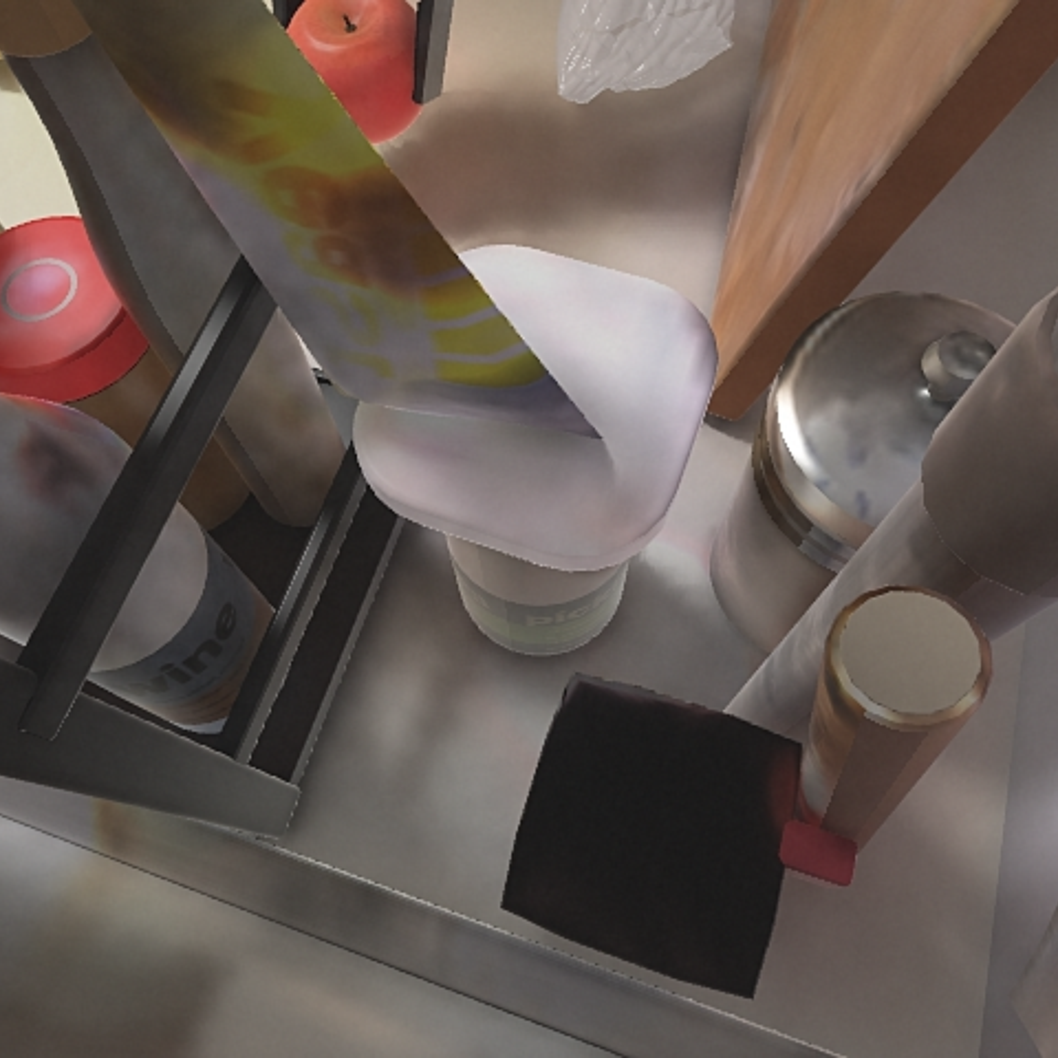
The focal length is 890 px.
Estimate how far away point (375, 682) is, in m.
0.392
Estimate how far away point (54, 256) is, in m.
0.302
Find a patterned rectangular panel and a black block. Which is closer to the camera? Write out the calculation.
Patterned rectangular panel: at (322, 252), depth ≈ 19.3 cm
Black block: at (699, 878), depth ≈ 22.4 cm
Depths: 19.3 < 22.4
Answer: patterned rectangular panel
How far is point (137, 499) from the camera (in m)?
0.205
